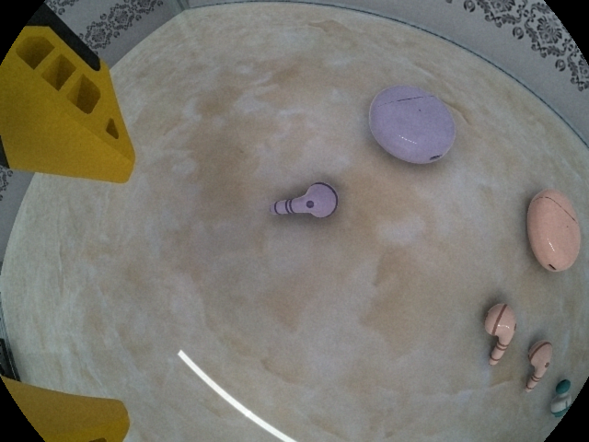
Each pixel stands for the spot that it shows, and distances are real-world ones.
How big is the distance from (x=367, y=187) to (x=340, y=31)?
6.83 inches

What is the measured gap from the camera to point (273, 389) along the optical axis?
88 mm

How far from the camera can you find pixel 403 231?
10.2 centimetres

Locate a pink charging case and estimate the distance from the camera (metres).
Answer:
(548, 225), 0.069 metres

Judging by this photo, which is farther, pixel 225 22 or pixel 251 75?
pixel 225 22

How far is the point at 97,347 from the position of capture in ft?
0.345

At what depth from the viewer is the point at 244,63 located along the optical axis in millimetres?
164

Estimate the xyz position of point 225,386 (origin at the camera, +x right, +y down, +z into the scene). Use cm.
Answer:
(-3.5, 8.3, 9.1)

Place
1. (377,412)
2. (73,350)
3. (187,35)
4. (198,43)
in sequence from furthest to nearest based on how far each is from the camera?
(187,35)
(198,43)
(73,350)
(377,412)

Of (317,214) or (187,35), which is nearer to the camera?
(317,214)

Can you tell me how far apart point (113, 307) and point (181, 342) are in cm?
6.3

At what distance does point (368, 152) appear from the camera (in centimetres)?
11.9

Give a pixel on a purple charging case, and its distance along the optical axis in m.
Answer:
(405, 120), 0.097 m

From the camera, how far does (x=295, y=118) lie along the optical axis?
0.133m

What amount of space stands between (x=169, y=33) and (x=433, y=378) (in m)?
0.494

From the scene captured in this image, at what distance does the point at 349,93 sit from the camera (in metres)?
0.135

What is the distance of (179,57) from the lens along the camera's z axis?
19.7 cm

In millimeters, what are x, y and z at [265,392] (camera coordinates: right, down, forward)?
(-14, 82, 88)

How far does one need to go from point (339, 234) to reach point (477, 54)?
10.40 inches
